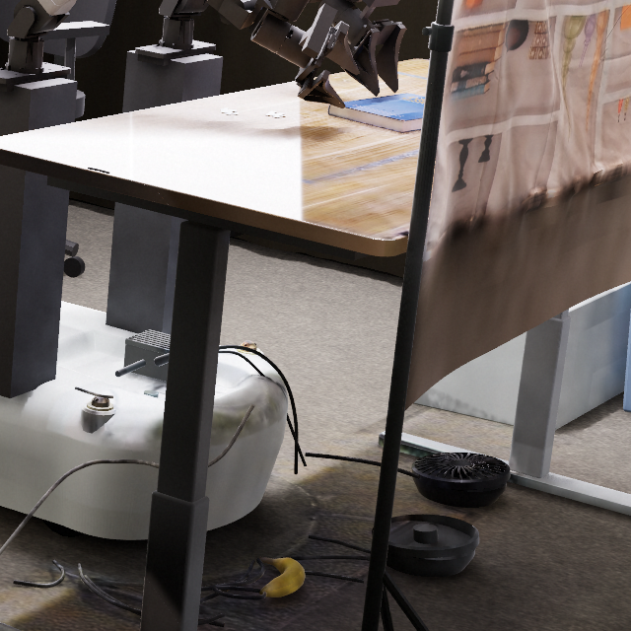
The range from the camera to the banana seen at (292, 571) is 3.9m.
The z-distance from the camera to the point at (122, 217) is 4.4m.
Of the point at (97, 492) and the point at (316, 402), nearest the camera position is the point at (97, 492).
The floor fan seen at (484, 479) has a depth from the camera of 4.4m.
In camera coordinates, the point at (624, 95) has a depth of 3.7m.
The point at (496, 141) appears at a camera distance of 3.2m.
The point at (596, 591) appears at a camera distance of 4.1m.
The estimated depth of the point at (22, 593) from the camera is 3.8m.
